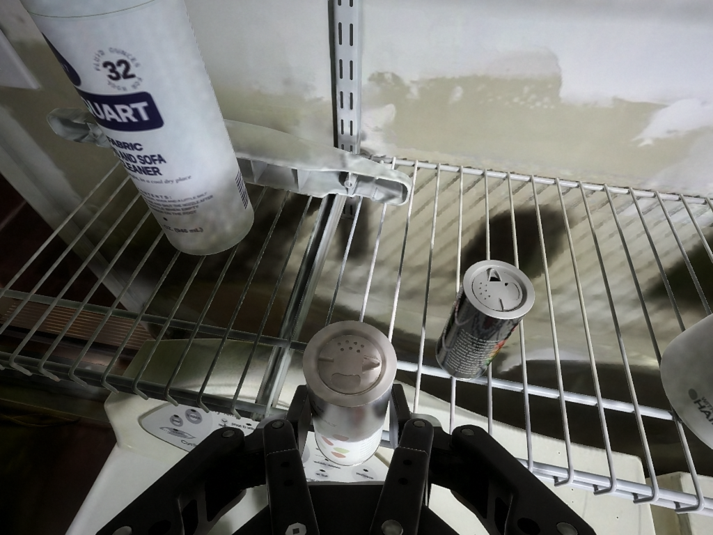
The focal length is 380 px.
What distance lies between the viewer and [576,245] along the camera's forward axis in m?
0.526

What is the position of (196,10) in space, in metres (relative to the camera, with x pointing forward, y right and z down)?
(0.371, -0.157, -0.252)

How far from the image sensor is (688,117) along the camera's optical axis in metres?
0.367

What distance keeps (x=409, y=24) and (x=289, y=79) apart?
139 millimetres

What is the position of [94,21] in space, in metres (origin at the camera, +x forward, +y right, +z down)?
(0.191, -0.132, -0.124)

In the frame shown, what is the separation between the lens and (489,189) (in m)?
0.477

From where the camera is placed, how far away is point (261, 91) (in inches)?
16.83

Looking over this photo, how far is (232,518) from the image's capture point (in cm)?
48.2

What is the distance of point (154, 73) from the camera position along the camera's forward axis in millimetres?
219

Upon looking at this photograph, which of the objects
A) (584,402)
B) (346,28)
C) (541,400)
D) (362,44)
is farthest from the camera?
(541,400)

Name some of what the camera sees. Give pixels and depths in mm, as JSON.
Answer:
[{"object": "white bottle", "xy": [158, 99], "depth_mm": 229}, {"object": "plastic strip", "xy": [343, 174], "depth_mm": 406}, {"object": "black can", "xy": [478, 338], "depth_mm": 225}, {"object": "small shaker", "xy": [358, 373], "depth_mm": 162}]

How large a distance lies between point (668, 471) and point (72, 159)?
5.890ft

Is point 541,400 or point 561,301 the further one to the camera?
point 541,400

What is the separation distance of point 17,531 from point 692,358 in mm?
1798

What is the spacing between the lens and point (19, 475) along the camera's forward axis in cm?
130.3

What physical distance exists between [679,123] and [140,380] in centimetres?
53.5

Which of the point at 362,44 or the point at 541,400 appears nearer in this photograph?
the point at 362,44

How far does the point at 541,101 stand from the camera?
14.97 inches
